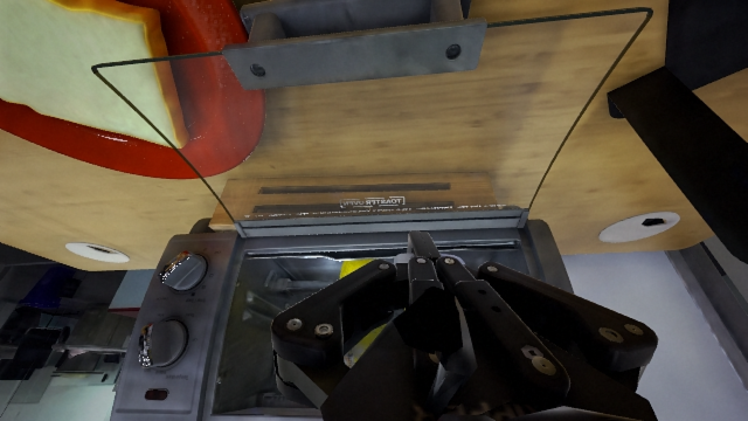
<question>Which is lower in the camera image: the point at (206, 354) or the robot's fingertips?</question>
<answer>the point at (206, 354)</answer>
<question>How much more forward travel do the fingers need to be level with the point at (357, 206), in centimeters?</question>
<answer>7.7 cm</answer>
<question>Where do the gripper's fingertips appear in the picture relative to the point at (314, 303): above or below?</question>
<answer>above</answer>
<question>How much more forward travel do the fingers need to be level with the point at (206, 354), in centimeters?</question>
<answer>1.9 cm</answer>
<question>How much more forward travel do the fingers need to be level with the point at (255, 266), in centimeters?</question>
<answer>10.2 cm</answer>
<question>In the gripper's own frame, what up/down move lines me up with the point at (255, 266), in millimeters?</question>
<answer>76 mm down</answer>
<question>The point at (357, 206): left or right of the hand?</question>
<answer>left</answer>
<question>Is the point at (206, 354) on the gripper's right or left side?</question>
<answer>left</answer>
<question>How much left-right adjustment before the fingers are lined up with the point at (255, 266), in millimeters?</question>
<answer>158 mm left</answer>
